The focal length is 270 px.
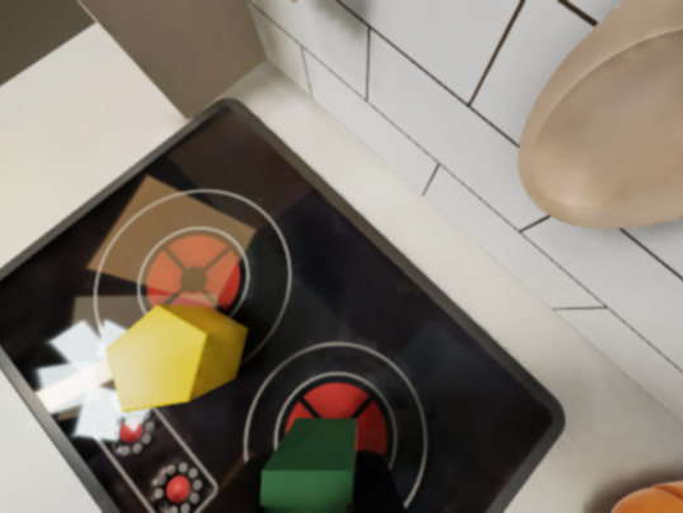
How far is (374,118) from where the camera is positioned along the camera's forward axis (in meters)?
0.144

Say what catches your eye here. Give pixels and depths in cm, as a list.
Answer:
- green block [323, 448]: 9.1 cm
- yellow block [192, 337]: 11.4 cm

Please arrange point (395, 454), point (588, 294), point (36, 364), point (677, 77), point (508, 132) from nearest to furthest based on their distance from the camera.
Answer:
point (677, 77)
point (508, 132)
point (588, 294)
point (395, 454)
point (36, 364)

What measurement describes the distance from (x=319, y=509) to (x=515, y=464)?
4.31 inches

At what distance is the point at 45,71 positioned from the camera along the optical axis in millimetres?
204

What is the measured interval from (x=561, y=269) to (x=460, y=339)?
5.8 centimetres

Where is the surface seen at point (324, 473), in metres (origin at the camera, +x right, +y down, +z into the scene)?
(-0.004, 0.061, 0.078)

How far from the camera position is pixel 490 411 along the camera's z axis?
13.3 centimetres

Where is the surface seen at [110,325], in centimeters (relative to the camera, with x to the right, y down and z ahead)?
(-12.1, 3.6, 15.9)

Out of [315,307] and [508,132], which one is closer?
[508,132]

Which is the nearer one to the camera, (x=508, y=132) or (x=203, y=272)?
(x=508, y=132)

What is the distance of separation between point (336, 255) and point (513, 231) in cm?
9.1

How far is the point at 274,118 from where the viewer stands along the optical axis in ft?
0.601

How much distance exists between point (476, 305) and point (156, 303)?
17.5 centimetres

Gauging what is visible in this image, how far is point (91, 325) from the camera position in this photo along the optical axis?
160mm

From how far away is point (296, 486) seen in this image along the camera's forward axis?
7.9cm

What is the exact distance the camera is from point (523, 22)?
0.063 m

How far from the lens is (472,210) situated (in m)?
0.136
